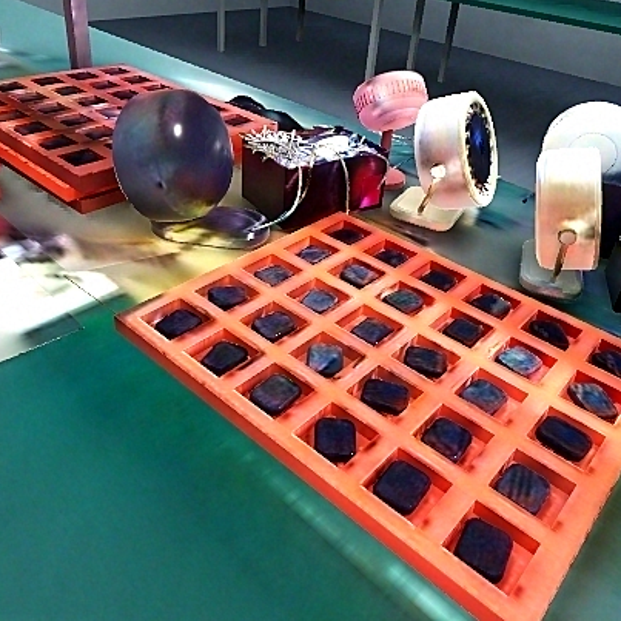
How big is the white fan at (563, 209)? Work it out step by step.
Physical span ≈ 17.6 cm
Opposite edges: (556, 297), (569, 148)
Span in pixels = sqrt((569 - 556)^2 + (297 - 148)^2) = 150 px
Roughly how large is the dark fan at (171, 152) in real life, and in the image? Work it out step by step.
Physical span ≈ 19.9 cm
Opposite edges: (145, 92), (213, 246)
Span in pixels = sqrt((213 - 145)^2 + (246 - 92)^2) = 168 px
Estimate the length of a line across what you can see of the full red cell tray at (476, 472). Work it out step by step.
Physical span ≈ 43.5 cm
Opposite edges: (188, 281), (602, 505)
Span in pixels = sqrt((602 - 188)^2 + (505 - 281)^2) = 471 px
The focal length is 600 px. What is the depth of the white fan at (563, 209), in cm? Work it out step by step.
Depth = focal length * physical span / span in pixels = 600 * 17.6 / 150 = 70.4 cm
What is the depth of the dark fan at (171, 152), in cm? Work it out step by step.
Depth = focal length * physical span / span in pixels = 600 * 19.9 / 168 = 71.1 cm
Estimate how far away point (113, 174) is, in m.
0.800
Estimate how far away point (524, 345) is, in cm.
61.5
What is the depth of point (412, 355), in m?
0.587
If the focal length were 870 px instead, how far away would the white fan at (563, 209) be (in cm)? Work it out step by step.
Depth = focal length * physical span / span in pixels = 870 * 17.6 / 150 = 102.1 cm
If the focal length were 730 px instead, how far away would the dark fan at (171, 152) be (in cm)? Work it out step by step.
Depth = focal length * physical span / span in pixels = 730 * 19.9 / 168 = 86.5 cm
